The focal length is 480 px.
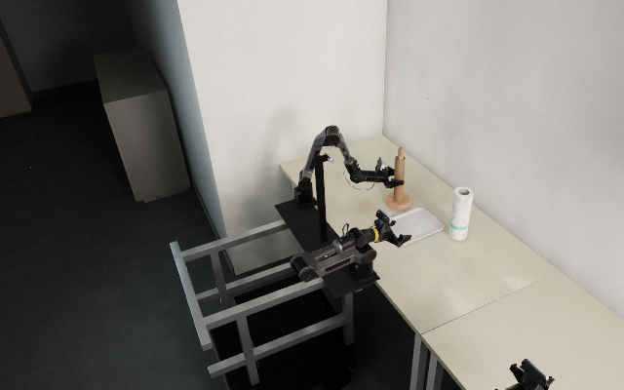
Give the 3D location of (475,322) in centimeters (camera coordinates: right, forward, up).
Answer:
(62.1, 182.2, -48.4)

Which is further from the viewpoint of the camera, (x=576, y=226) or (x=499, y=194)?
(x=499, y=194)

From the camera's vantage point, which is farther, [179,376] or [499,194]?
[179,376]

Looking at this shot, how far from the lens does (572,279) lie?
1961mm

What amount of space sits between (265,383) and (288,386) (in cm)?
13.4

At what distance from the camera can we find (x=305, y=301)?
237.9cm

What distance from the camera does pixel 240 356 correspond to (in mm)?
2092

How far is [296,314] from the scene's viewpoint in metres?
2.317

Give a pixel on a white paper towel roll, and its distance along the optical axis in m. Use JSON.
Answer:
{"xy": [460, 228], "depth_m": 2.161}

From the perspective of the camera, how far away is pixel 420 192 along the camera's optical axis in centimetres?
253.0

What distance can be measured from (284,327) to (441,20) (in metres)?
1.617

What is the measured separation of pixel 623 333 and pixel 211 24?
7.054ft

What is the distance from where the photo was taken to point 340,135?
7.394ft

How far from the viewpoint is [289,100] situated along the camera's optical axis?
2.668 metres

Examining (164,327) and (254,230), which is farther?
(164,327)

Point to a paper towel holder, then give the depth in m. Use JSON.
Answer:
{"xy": [392, 204], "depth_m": 2.422}

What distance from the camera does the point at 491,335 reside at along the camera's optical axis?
69.57 inches

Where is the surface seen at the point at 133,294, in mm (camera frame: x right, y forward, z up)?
(-1151, 3082, -643)

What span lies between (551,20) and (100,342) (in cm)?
277.1
